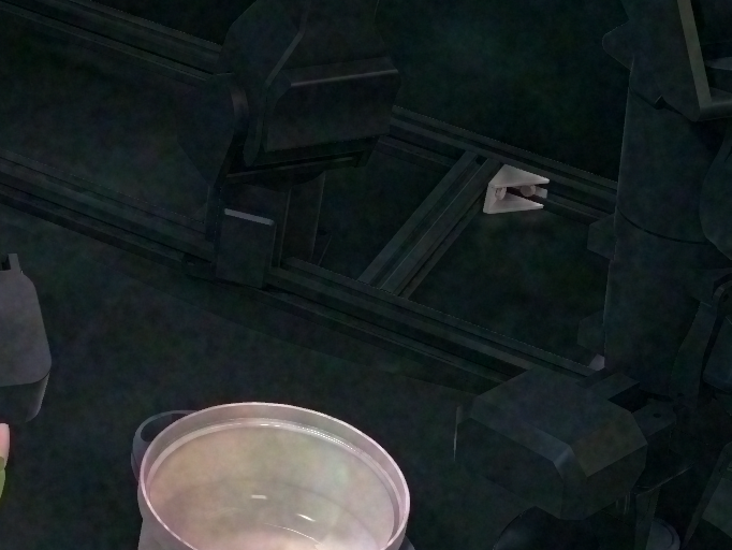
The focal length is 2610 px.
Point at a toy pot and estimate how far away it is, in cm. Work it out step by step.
Location: (291, 531)
Opposite edges: (139, 540), (406, 523)
Apparent size = √((406 - 139)² + (540 - 523)²) = 268 px
Actual size ≈ 11.3 cm
Depth = focal length · actual size / apparent size = 2610 · 11.3 / 268 = 110.0 cm
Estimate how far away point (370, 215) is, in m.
1.38
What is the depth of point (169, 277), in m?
1.32
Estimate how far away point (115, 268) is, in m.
1.32
